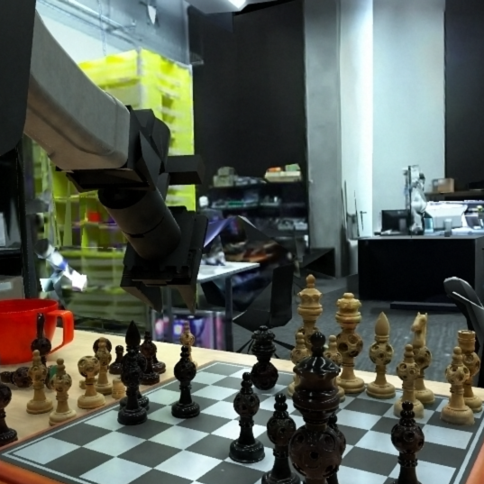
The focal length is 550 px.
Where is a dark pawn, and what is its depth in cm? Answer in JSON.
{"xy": [134, 375], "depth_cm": 51.6}
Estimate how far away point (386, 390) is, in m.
0.570
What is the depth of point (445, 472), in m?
0.408
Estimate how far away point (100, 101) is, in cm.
43.1
